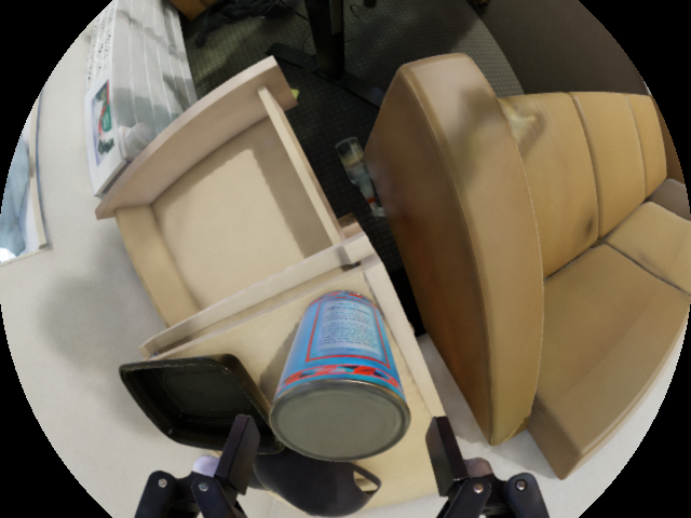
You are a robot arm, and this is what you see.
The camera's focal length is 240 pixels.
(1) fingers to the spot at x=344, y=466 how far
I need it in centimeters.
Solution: 22.4 centimeters
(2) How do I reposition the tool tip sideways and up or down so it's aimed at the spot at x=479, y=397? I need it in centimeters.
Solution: 25.8 centimeters right, 24.4 centimeters down
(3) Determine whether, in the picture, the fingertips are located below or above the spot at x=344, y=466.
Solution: above
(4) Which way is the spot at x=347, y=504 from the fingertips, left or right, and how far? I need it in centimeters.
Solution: 0.4 centimeters right
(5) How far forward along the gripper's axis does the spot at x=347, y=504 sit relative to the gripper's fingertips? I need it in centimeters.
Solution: 1.3 centimeters
